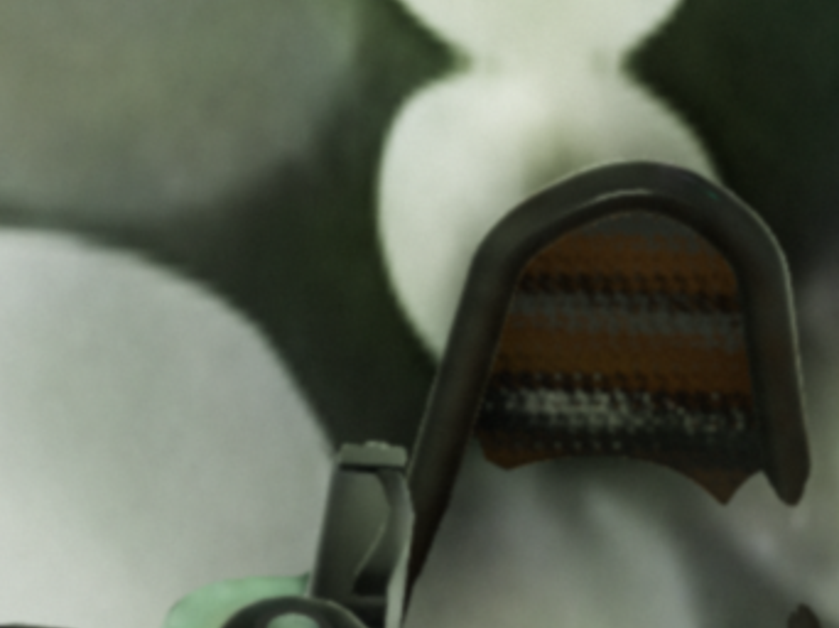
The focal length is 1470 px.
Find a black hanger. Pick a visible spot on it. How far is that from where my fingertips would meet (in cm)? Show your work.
Where the fingertips would meet: at (701, 513), depth ≈ 16.7 cm
Black hanger: at (700, 315), depth ≈ 19.8 cm
Forward = object depth − fingertip depth = 19.8 − 16.7 = 3.1 cm
Right of the fingertips ≈ 0.5 cm
Down from the fingertips ≈ -2.1 cm
Total distance = √(forward² + right² + down²) = √(3.1² + 0.5² + (-2.1)²) = 3.8 cm
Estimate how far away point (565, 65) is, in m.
0.21
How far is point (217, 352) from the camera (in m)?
0.20
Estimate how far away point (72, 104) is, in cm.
20.4
